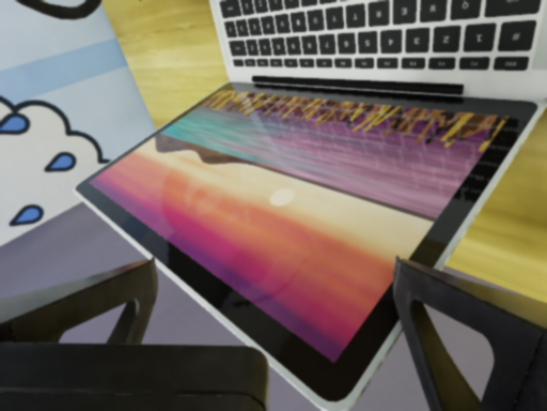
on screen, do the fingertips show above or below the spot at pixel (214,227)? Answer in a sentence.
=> In the camera image, the fingertips are below the spot at pixel (214,227).
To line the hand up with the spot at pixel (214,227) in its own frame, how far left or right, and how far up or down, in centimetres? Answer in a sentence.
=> It's 3.6 cm left and 1.2 cm down in the gripper's frame.
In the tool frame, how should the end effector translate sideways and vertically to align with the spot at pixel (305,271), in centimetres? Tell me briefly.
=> Go 1.4 cm right and 1.1 cm down.
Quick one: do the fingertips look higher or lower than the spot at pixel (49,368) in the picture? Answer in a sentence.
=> The fingertips are higher in the picture.
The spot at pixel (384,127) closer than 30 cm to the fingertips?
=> yes
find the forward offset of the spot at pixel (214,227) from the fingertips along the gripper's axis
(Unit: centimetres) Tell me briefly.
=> 6.8 cm or so.
